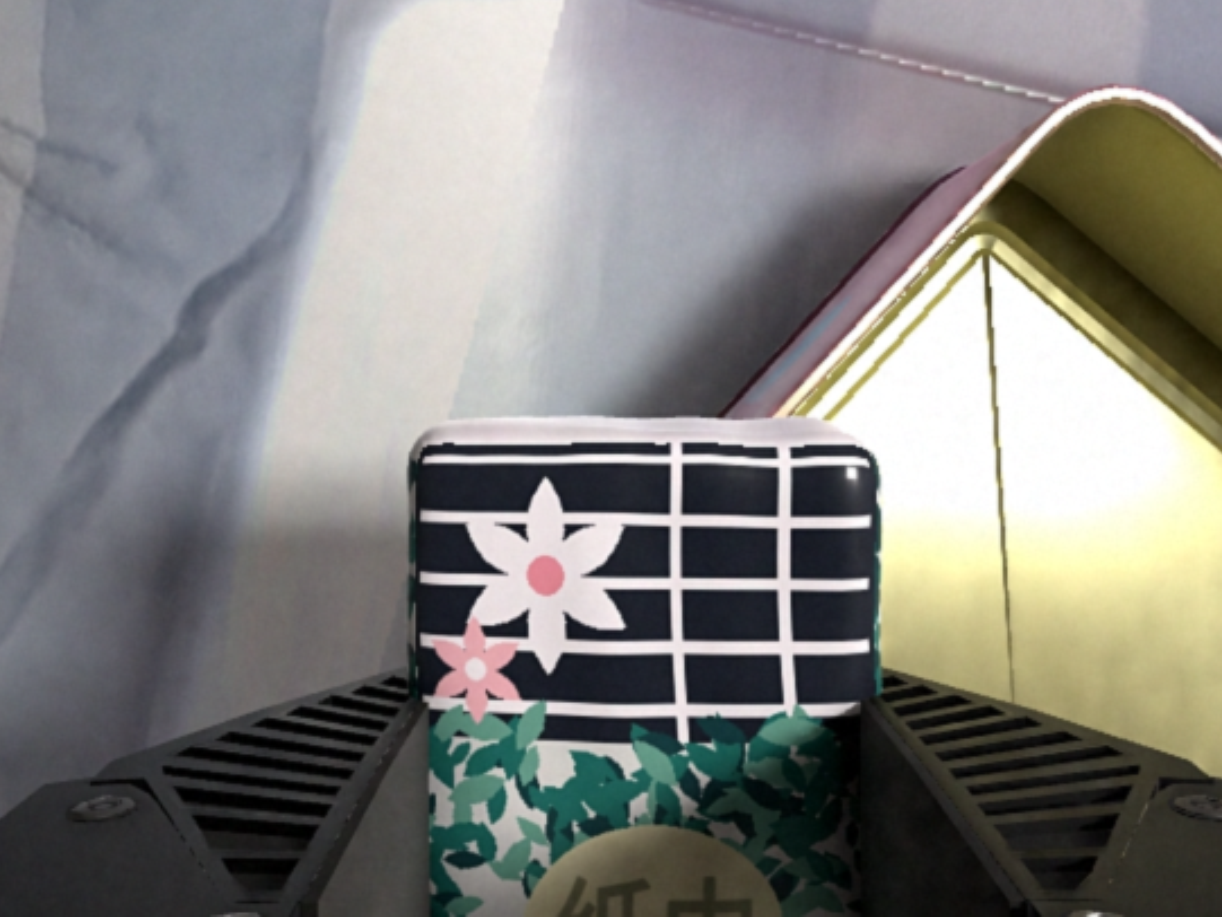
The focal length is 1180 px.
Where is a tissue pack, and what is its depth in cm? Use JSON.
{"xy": [710, 595], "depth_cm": 12.7}
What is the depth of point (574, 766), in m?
0.13
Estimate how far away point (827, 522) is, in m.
0.13
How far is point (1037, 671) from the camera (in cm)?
25.4
